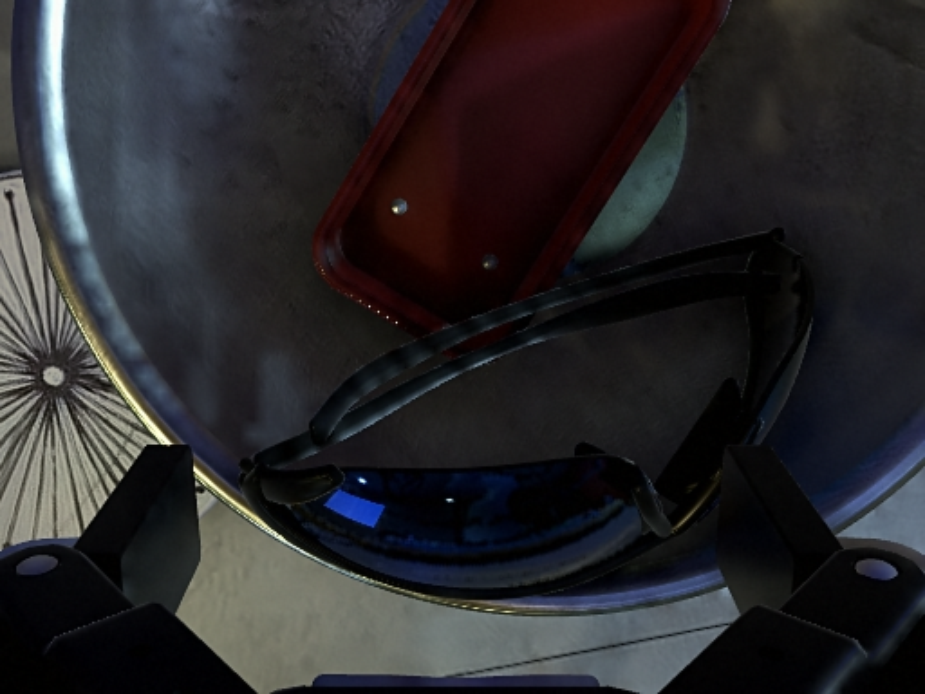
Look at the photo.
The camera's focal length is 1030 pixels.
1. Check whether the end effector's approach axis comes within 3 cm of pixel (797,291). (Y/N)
N
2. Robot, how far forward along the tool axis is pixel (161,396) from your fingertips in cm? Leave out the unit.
1.9
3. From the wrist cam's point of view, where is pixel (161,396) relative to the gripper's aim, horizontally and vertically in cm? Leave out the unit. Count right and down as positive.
[-5.7, -0.7]
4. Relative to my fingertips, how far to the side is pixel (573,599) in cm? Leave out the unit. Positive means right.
2.2
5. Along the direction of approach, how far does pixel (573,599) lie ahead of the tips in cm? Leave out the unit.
1.1
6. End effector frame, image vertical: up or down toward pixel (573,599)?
down
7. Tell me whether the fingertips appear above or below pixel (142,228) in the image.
below
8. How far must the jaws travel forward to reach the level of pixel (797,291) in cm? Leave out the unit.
5.0
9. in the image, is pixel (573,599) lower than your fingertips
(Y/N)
Y
